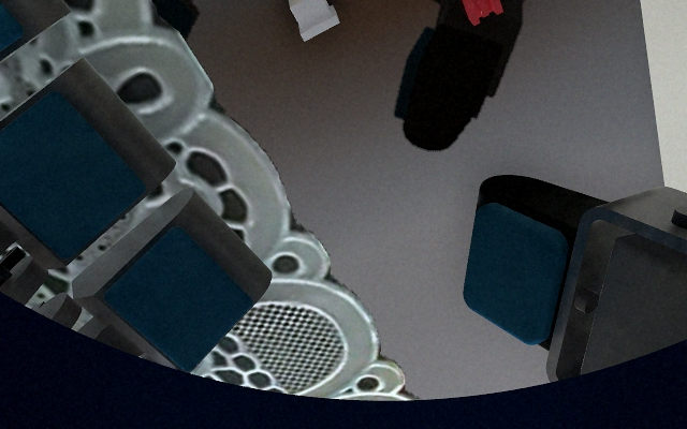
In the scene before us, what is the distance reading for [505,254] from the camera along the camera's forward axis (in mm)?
111

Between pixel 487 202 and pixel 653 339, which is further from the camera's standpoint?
pixel 487 202

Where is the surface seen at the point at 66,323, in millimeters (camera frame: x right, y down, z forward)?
(-50, 20, 116)

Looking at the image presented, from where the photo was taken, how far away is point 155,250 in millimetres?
115

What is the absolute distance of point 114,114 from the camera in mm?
110

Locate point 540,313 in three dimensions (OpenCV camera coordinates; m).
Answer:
(0.033, 0.017, 0.107)

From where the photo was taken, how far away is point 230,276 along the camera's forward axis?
12.5 centimetres

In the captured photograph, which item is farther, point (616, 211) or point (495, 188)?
point (495, 188)

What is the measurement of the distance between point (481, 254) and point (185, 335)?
5.7cm

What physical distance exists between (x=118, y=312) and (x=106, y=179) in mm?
24

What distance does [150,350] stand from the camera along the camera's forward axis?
0.397ft

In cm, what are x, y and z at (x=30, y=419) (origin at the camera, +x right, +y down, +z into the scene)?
(-0.9, 0.6, 1.8)

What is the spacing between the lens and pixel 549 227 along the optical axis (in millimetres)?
106

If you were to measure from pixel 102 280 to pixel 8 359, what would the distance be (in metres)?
0.11

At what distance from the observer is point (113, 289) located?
11.3cm

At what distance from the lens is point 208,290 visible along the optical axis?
12.1cm

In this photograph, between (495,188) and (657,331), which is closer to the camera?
(657,331)

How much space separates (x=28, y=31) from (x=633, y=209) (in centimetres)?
9.5

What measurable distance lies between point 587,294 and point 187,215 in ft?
0.24

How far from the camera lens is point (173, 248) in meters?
0.12
